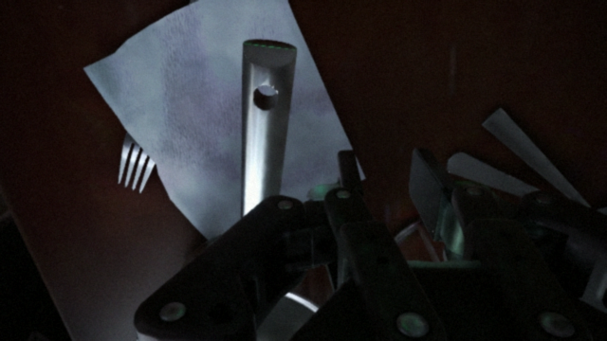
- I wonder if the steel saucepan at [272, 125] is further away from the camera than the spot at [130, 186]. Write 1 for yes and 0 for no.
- 0
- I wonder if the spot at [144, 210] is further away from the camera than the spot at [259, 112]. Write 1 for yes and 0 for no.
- 1
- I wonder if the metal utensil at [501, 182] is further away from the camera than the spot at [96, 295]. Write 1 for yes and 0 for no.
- 0
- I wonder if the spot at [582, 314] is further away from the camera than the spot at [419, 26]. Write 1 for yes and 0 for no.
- 0
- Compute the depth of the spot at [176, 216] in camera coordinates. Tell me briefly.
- The distance from the camera to the spot at [176, 216] is 33.0 centimetres.
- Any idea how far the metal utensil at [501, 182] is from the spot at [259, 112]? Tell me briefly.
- The distance of the metal utensil at [501, 182] from the spot at [259, 112] is about 21.7 centimetres.
